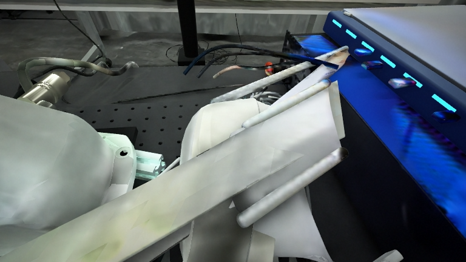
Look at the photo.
fingertip plane to point [376, 100] (centimeters): 9.0
in-hand camera vertical offset from the gripper's centerline to point [376, 100] (centimeters; count up as positive): 11.6
point [204, 80]/point [450, 25] closer to jaws: point [204, 80]
point [376, 100] left/right from fingers (centimeters; count right as positive): 16.9
